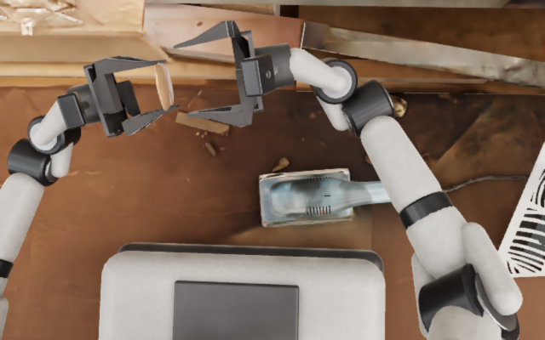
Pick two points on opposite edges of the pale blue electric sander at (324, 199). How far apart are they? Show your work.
Physical size ≈ 10.5 cm
Opposite edges: (323, 170), (326, 223)
Apparent size = √((326 - 323)² + (223 - 170)²) = 53 px
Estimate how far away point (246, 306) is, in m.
0.726
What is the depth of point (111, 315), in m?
0.753
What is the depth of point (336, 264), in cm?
74.2
